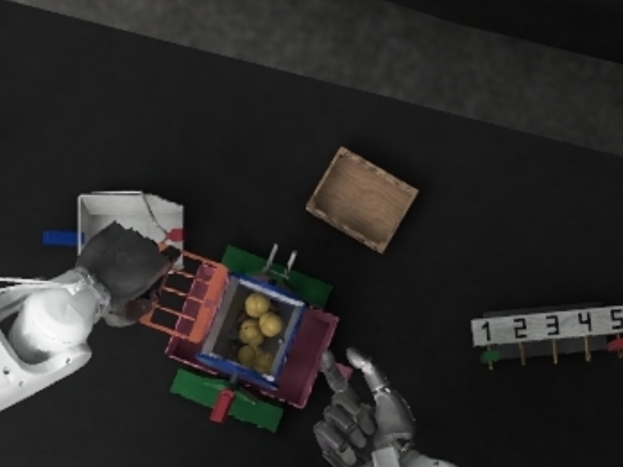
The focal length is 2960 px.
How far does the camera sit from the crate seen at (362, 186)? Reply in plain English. Roughly 373 centimetres.
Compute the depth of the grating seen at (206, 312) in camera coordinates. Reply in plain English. Depth: 353 centimetres.
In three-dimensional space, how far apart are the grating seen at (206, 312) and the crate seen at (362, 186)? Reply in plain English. It's about 32 centimetres.
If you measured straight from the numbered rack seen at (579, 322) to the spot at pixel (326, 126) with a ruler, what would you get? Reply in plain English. About 41 centimetres.
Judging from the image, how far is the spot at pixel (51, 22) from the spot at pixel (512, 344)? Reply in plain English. Roughly 71 centimetres in a straight line.
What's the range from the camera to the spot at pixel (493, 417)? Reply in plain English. Around 371 centimetres.
